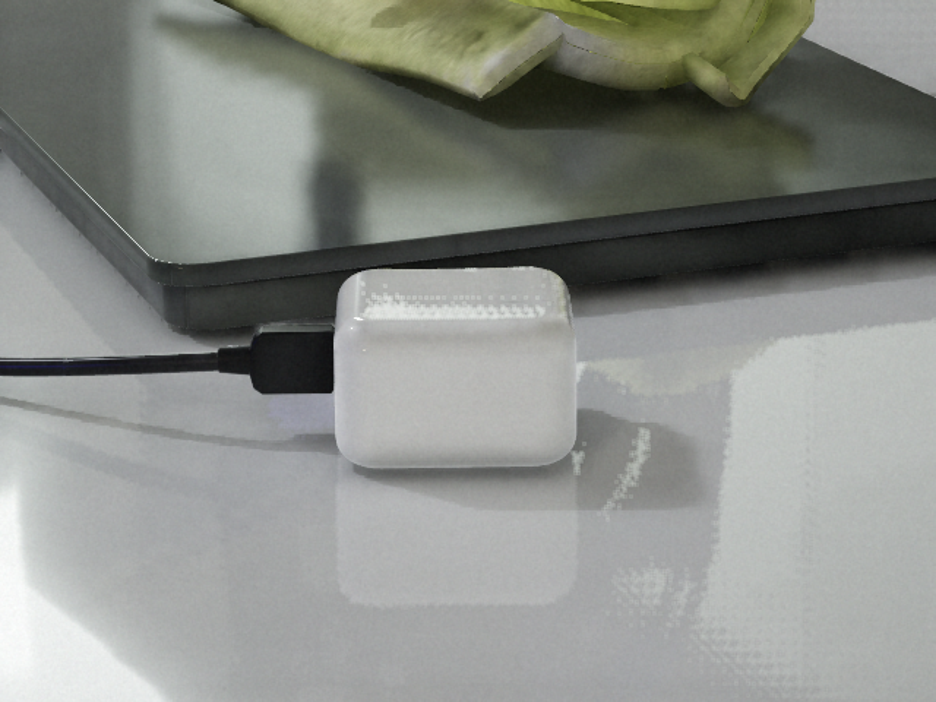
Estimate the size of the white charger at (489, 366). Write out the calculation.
Physical span ≈ 4.5 cm
Edges: (333, 370), (575, 365)
Span in pixels = √((575 - 333)² + (370 - 365)²) = 242 px
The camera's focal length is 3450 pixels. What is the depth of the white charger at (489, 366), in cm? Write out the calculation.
Depth = focal length × physical span / span in pixels = 3450 × 4.5 / 242 = 64.2 cm
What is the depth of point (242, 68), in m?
0.904
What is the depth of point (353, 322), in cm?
63.9
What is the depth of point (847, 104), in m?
0.848
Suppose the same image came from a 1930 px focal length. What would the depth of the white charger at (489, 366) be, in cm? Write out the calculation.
Depth = focal length × physical span / span in pixels = 1930 × 4.5 / 242 = 35.9 cm
